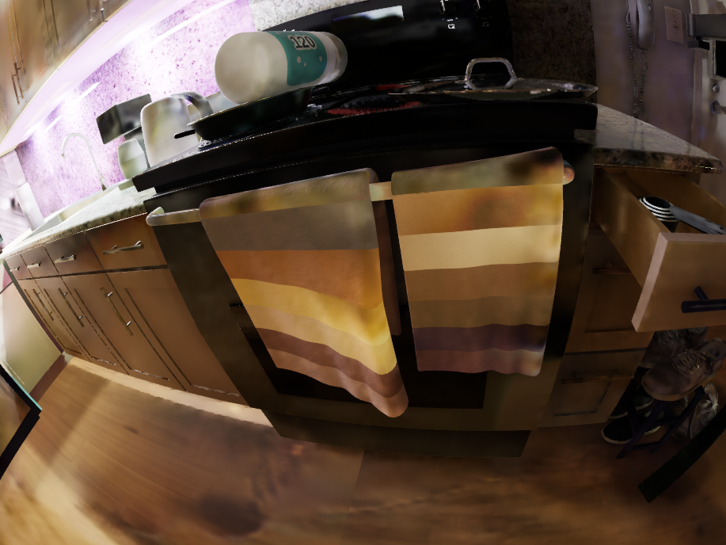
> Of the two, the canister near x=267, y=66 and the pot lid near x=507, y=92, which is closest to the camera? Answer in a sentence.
Weighing the canister near x=267, y=66 against the pot lid near x=507, y=92 for camera distance, the nearer is the pot lid.
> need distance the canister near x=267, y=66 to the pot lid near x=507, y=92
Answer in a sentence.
The Euclidean distance from the canister near x=267, y=66 to the pot lid near x=507, y=92 measures 13.3 inches.
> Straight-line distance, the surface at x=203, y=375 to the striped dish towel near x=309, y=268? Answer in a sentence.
The striped dish towel near x=309, y=268 lies at a distance from the surface at x=203, y=375 of about 33.5 inches.
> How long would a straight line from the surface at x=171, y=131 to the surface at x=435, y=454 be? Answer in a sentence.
The 3D distance between the surface at x=171, y=131 and the surface at x=435, y=454 comes to 44.5 inches.
